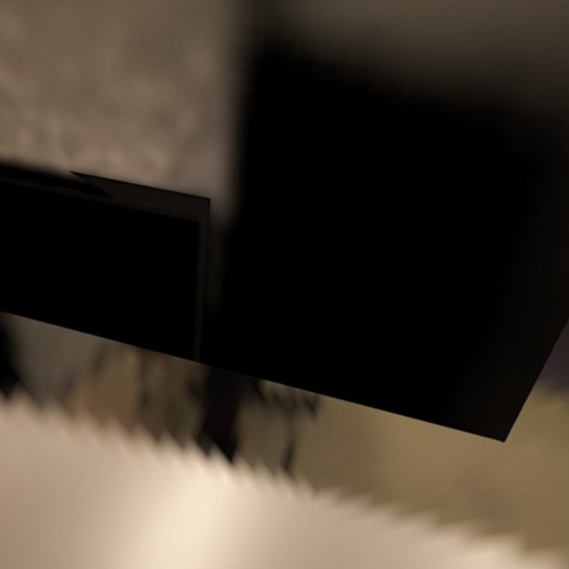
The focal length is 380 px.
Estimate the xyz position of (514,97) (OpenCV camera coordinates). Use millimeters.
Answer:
(897, -730, 1458)

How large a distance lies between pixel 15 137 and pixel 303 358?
194.3 cm

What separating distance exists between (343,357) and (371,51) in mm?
1456

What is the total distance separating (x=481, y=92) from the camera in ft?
4.835

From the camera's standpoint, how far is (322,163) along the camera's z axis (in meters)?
1.705

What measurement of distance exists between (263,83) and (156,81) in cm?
50.6

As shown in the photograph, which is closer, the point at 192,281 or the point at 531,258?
the point at 531,258

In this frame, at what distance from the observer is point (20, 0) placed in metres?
1.713

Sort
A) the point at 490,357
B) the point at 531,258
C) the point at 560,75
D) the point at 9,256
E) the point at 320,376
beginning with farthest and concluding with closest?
the point at 9,256, the point at 320,376, the point at 490,357, the point at 531,258, the point at 560,75

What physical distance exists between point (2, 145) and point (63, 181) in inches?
14.79

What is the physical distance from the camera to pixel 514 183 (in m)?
1.571

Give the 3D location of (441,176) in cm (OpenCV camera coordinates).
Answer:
(67.8, -46.6, 162.1)

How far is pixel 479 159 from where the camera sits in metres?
1.565

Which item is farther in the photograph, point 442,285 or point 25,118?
point 25,118

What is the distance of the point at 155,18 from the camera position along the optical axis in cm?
162.2

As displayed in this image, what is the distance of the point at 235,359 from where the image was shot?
2236 mm

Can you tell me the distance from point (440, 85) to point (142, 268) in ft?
5.621

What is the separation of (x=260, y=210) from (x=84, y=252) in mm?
1096

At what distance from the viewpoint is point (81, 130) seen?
1891mm

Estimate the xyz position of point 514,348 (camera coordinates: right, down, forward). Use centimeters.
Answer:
(113.1, 31.5, 184.5)

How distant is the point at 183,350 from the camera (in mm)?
2293

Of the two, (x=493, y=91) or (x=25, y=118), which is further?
(x=25, y=118)

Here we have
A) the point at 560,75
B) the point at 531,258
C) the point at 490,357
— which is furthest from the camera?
the point at 490,357
